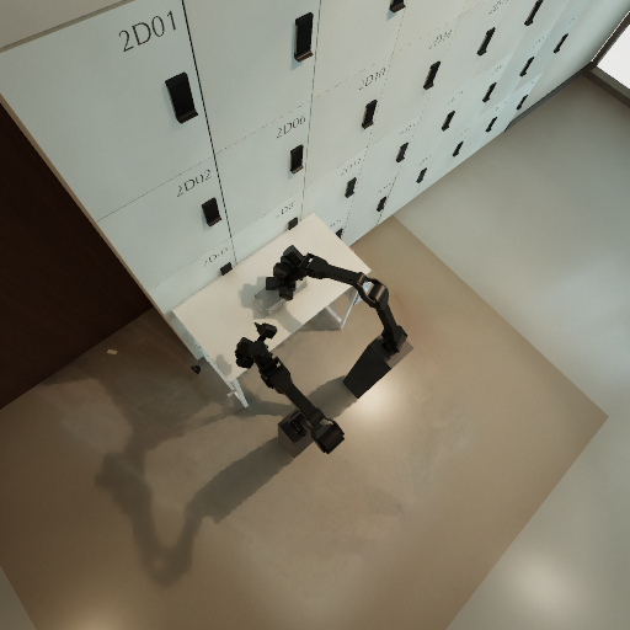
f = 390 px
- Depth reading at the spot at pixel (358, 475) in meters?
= 2.17
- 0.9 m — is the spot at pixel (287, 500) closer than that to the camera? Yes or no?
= no
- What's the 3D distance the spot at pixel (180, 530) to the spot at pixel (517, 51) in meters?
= 3.13
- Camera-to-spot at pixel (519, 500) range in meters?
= 2.20
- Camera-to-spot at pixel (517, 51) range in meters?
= 2.15
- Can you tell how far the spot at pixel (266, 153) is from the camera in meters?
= 1.30
